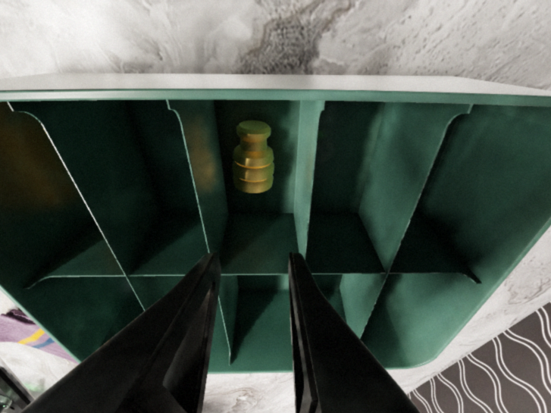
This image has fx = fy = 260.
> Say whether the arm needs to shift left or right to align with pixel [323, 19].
right
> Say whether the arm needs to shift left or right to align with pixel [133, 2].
left
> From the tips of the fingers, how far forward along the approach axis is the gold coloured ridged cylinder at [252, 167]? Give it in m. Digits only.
0.067
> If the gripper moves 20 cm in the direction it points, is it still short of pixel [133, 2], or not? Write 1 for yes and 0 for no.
0
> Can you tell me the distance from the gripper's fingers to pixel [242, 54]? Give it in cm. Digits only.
12.7
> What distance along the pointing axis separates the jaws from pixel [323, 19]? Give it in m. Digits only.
0.104
